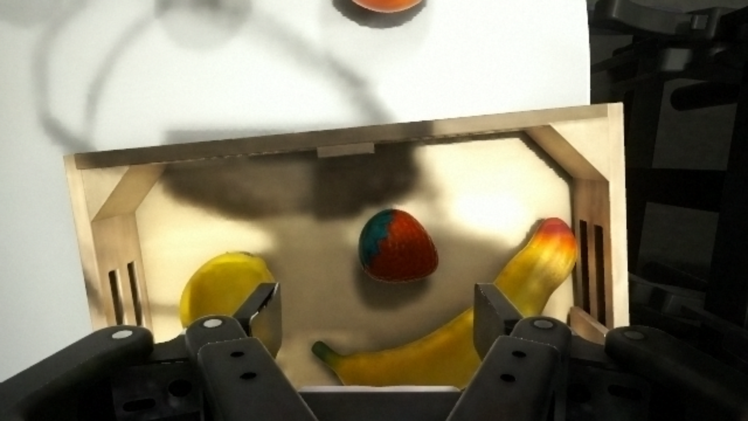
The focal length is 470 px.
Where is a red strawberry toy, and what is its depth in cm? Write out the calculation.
Position in the image: (400, 261)
Edge pixels: (357, 245), (435, 245)
Apparent size = 435 - 357 = 78 px
True size ≈ 4.6 cm
Depth = focal length · true size / apparent size = 470 · 4.6 / 78 = 27.7 cm
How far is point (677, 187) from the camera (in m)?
0.75
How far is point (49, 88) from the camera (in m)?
0.30
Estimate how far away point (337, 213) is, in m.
0.30
